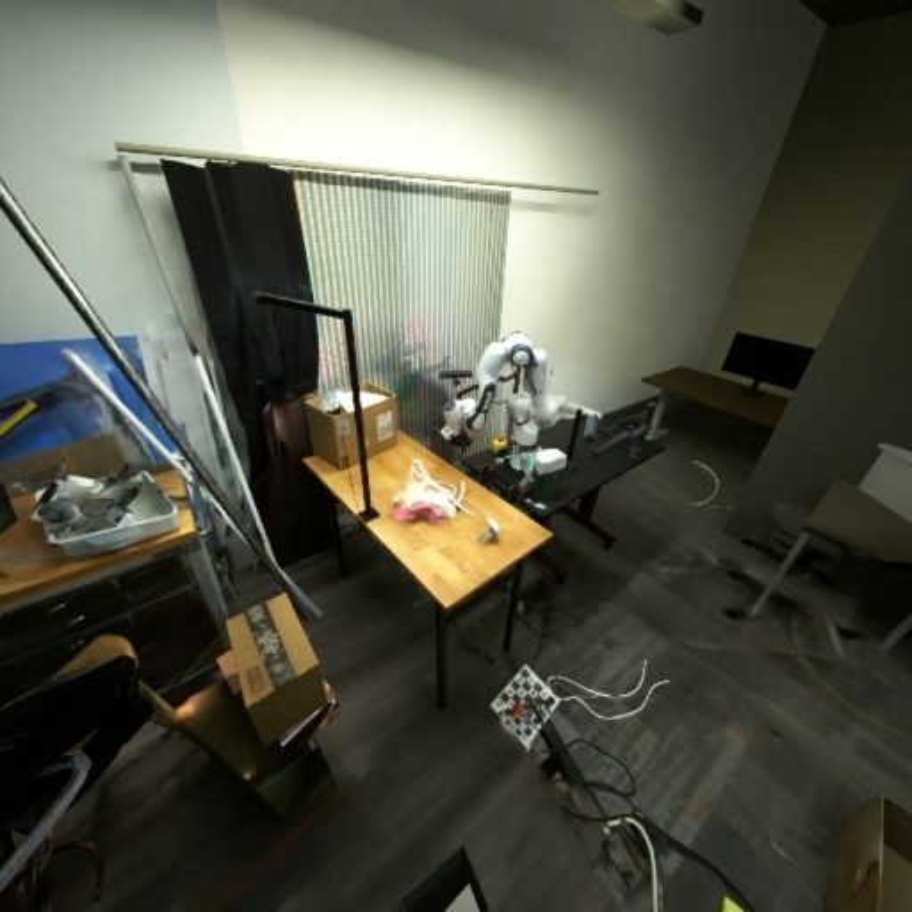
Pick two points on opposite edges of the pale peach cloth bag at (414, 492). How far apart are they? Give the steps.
True span ≈ 18.4 cm
Edge pixels: (400, 506), (429, 479)
Apparent span = √((429 - 400)² + (506 - 479)²) = 40 px
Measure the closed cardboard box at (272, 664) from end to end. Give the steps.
True span ≈ 41.5 cm
Edge pixels: (246, 609), (300, 723)
Apparent span = √((300 - 246)² + (723 - 609)²) = 126 px
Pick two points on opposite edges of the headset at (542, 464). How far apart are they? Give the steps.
True span ≈ 21.9 cm
Edge pixels: (522, 468), (566, 460)
Apparent span = √((566 - 522)² + (468 - 460)²) = 45 px
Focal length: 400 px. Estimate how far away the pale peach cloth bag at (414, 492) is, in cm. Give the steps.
Distance = focal length · true span / apparent span = 400 · 18.4 / 40 = 184.0 cm
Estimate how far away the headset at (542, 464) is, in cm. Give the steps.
Distance = focal length · true span / apparent span = 400 · 21.9 / 45 = 194.7 cm
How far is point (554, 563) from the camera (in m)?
2.59
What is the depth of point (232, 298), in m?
1.76
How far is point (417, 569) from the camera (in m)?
1.50
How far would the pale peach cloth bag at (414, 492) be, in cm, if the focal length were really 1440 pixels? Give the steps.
Distance = focal length · true span / apparent span = 1440 · 18.4 / 40 = 662.4 cm
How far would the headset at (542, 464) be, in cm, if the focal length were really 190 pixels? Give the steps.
Distance = focal length · true span / apparent span = 190 · 21.9 / 45 = 92.5 cm
